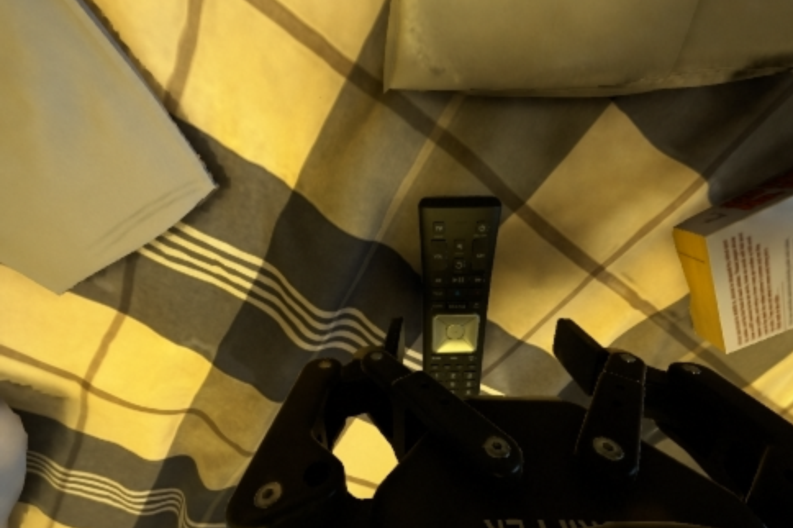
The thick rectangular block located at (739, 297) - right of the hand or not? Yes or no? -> Yes.
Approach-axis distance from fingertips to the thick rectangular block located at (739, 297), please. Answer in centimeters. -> About 3.3cm.
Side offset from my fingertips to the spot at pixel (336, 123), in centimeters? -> Left by 8.4cm.
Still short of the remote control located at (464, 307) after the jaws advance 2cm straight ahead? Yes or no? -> Yes.
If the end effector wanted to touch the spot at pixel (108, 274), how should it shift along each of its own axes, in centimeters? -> Left by 26.1cm, up by 1.5cm and forward by 4.6cm.
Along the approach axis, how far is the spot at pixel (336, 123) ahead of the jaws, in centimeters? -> About 4.4cm.
